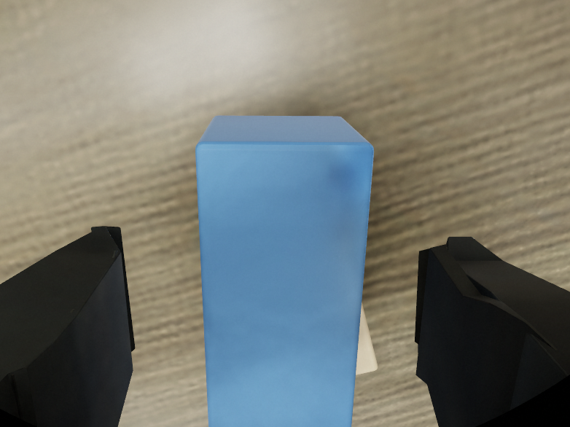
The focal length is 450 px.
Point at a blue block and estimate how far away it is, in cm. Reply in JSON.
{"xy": [269, 383], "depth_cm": 8.3}
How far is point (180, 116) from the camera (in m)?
0.12
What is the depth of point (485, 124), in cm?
12.6
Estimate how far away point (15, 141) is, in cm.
12.8
